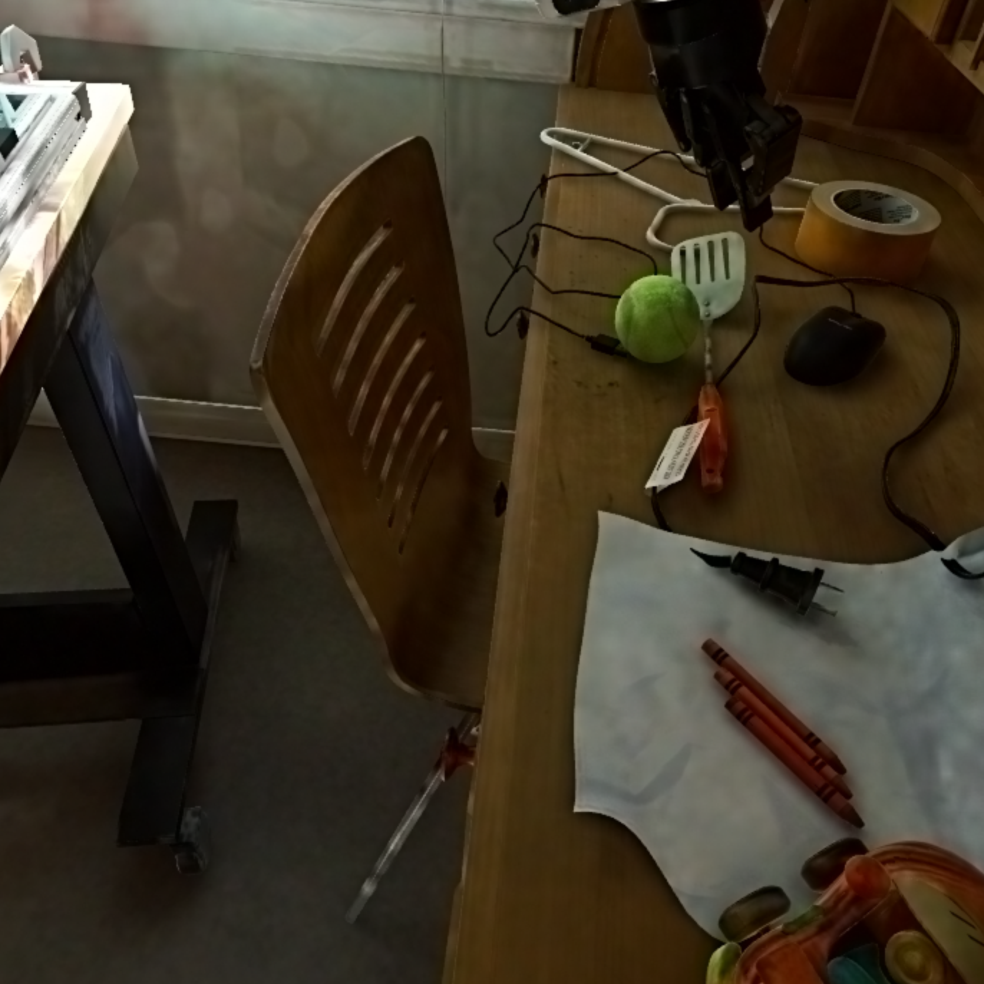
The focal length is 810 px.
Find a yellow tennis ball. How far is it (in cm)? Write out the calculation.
Location: (641, 313)
Endpoints: (657, 275), (657, 362)
Span in pixels = 362 - 275 = 87 px
Real span ~ 6.2 cm
Depth = focal length * real span / span in pixels = 810 * 6.2 / 87 = 57.7 cm
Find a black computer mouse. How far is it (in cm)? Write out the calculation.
Location: (842, 356)
Endpoints: (794, 331), (868, 365)
Span in pixels = sqrt((868 - 794)**2 + (365 - 331)**2) = 81 px
Real span ~ 6.3 cm
Depth = focal length * real span / span in pixels = 810 * 6.3 / 81 = 63.0 cm
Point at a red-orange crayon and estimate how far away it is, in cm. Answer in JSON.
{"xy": [822, 785], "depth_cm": 36.9}
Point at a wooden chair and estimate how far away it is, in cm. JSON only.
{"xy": [339, 373], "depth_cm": 67.0}
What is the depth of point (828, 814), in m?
0.37
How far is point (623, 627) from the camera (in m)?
0.43
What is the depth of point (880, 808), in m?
0.37
